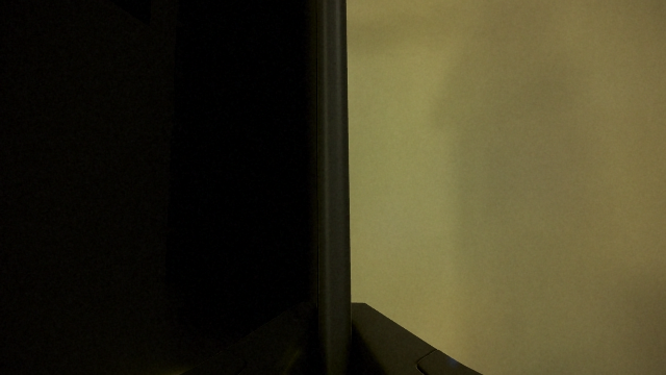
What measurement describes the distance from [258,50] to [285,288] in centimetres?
10.9

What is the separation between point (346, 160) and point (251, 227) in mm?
161

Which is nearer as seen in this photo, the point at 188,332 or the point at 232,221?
the point at 188,332

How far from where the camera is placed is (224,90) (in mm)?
255

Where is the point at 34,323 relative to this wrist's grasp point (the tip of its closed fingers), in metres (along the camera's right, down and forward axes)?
(-0.075, 0.007, 0.027)

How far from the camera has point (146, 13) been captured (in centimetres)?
21.2

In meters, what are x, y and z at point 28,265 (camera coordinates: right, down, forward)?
(-0.076, 0.019, 0.158)

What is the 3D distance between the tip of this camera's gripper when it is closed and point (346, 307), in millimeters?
27

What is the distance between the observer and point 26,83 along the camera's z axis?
0.16 metres

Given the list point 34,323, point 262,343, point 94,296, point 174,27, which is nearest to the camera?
point 262,343

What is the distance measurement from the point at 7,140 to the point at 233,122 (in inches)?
4.43

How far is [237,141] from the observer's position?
26.2 cm

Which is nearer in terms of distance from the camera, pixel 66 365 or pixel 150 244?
pixel 66 365

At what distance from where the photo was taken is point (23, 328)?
0.510 feet

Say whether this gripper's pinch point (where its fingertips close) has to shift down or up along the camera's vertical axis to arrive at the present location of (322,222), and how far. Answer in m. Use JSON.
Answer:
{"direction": "up", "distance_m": 0.021}

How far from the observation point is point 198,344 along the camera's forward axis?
224 millimetres

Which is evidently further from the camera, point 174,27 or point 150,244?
point 174,27

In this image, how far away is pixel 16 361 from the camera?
0.15 m

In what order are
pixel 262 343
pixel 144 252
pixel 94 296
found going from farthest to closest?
pixel 144 252 > pixel 94 296 > pixel 262 343

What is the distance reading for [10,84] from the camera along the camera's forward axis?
0.16 m

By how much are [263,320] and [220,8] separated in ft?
0.43

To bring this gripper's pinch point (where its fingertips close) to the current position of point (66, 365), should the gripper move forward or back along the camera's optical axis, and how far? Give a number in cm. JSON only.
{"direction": "forward", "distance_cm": 3.5}

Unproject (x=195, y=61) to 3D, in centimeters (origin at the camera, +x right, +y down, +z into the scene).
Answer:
(-5.1, -4.7, 23.7)

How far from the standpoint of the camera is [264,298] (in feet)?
0.90

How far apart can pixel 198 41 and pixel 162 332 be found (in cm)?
10.8

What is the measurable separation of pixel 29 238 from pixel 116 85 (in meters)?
0.06

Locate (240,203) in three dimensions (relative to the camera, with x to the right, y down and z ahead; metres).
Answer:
(-0.038, 0.007, 0.260)
